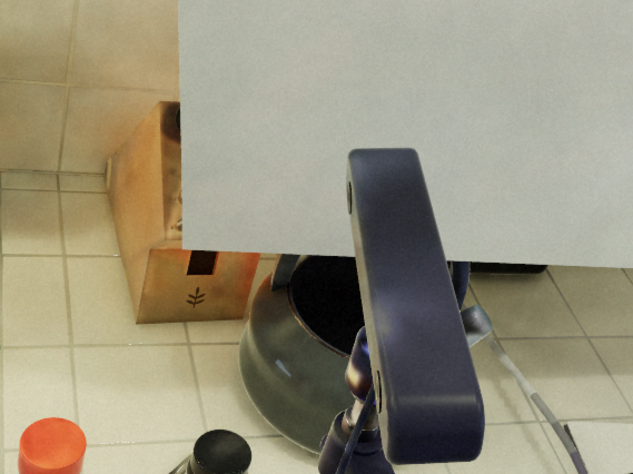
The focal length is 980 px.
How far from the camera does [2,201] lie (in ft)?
3.320

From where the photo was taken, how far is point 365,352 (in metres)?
0.418

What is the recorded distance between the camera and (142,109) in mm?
1041

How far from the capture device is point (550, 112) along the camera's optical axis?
0.740 metres

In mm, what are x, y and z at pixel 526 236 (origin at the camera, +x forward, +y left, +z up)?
(826, -178, 0)

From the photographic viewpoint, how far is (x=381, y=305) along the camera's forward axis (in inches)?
14.38

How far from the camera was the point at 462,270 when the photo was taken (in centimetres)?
84.3

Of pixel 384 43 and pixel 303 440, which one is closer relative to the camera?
pixel 384 43

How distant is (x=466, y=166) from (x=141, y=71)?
407 millimetres

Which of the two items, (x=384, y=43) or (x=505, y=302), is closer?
(x=384, y=43)

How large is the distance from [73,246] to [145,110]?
16.5cm

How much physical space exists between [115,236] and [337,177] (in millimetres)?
361

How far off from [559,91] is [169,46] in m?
0.435

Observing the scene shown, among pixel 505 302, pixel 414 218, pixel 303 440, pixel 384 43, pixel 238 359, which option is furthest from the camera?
pixel 505 302

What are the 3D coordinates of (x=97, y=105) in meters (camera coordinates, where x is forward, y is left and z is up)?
(1.024, 0.227, 0.137)

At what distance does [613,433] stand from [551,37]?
0.440 m

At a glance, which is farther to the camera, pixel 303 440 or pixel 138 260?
pixel 138 260

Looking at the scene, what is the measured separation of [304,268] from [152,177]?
178 mm

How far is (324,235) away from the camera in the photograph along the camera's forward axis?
767 millimetres

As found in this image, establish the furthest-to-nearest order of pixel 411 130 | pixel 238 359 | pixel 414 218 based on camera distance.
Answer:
pixel 238 359 → pixel 411 130 → pixel 414 218

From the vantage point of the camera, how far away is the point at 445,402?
0.328 meters

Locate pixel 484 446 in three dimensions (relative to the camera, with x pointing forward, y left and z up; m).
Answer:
(0.912, -0.156, -0.194)

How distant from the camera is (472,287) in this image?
3.576 feet
